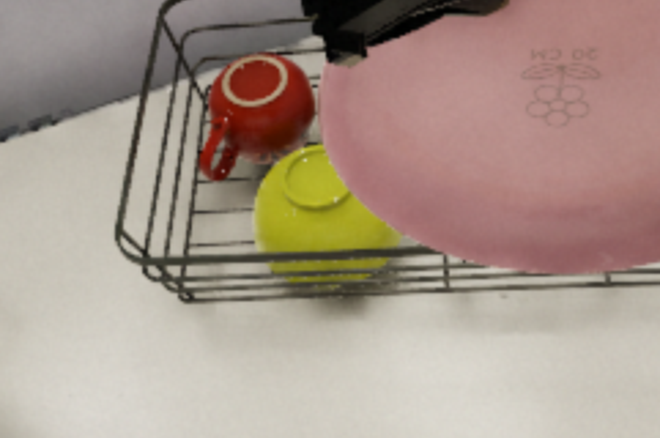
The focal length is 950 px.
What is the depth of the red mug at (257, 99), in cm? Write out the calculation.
Actual size ≈ 8.4 cm
Edge pixels: (257, 54), (257, 163)
Size in the image = 163 - 54 = 109 px
Distance from the camera = focal length × actual size / size in the image = 950 × 8.4 / 109 = 73.2 cm
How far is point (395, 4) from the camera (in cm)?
27.5
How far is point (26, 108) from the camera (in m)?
0.878
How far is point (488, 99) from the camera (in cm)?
41.1
